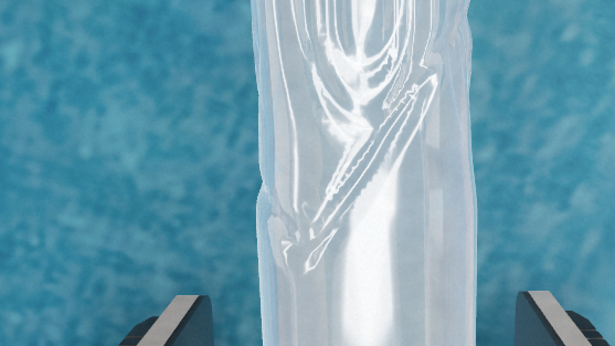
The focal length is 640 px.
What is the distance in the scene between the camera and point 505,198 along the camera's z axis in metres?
0.173

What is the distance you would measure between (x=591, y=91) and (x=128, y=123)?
0.126m

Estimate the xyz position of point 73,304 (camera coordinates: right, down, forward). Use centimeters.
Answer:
(-6.5, 3.7, 18.8)

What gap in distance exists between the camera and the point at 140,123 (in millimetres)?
181

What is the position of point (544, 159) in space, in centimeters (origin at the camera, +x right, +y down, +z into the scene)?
(6.6, -0.4, 17.1)

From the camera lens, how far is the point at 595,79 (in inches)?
6.58

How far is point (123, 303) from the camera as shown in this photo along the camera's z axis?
0.187 m

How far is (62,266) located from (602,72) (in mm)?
158

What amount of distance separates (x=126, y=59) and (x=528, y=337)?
125 millimetres

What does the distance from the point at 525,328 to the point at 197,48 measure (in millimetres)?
110

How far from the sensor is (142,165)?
18.2cm

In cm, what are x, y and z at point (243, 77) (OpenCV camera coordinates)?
(-1.6, -2.5, 17.7)

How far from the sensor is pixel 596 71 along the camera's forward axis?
0.167m

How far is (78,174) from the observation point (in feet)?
0.603

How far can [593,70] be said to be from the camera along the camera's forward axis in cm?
16.7

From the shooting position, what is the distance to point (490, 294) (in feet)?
0.578

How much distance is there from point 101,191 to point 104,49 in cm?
3.8

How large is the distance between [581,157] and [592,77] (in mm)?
22
